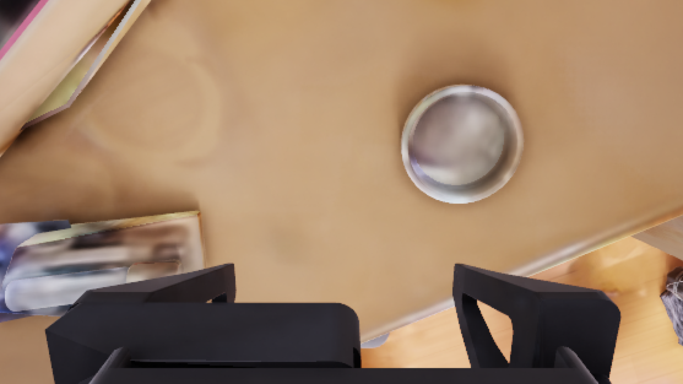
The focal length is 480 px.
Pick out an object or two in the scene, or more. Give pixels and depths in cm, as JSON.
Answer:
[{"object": "round metal container", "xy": [455, 151], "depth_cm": 33.5}]

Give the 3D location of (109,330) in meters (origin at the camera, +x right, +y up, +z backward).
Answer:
(-0.052, -0.031, -0.109)

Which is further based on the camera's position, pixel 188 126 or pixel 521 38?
pixel 188 126

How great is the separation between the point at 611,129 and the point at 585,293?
255 millimetres

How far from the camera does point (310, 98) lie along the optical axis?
0.330 metres

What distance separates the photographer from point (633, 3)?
302mm

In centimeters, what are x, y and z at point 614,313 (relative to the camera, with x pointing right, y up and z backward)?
(6.7, -3.0, -11.7)

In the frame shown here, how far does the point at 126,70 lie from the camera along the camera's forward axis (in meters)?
0.328

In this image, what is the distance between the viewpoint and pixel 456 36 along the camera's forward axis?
313 mm

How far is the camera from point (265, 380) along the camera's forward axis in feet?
0.299

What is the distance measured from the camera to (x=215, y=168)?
13.74 inches

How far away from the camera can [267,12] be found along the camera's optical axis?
312 millimetres

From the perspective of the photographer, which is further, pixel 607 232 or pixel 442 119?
pixel 607 232

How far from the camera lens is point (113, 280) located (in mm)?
344

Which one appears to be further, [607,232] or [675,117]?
[607,232]

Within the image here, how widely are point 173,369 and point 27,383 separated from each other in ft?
1.394

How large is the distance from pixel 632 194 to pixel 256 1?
0.297m

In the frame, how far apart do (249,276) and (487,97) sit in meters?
0.223
